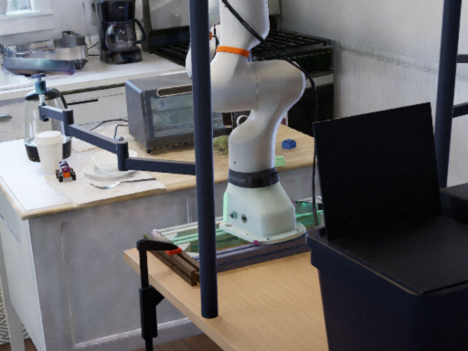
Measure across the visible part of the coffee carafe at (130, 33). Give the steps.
Actual size: about 20.4 cm
Edge pixels: (106, 37), (145, 31)
Size in the image = sqrt((145 - 106)^2 + (37 - 31)^2) = 39 px
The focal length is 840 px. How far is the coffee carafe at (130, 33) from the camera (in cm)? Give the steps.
Distance = focal length * actual size / size in the image = 840 * 20.4 / 39 = 439.4 cm
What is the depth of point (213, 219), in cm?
164.0
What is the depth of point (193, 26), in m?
1.499
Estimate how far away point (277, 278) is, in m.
1.874
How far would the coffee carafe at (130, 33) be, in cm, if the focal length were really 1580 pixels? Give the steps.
Distance = focal length * actual size / size in the image = 1580 * 20.4 / 39 = 826.5 cm
